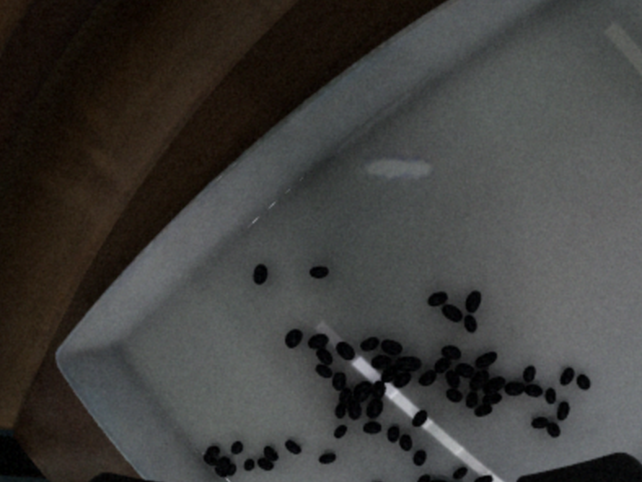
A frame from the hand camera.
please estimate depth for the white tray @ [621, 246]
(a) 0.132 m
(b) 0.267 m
(a)
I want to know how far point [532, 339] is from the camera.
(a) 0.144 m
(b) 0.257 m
(a)
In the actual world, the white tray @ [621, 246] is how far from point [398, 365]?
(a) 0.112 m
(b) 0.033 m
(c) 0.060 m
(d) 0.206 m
(a)
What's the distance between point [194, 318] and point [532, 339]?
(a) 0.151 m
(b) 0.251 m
(a)
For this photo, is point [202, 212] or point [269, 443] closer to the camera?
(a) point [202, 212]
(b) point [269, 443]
(a)
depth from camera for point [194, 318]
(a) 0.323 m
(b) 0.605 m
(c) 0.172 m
(c)
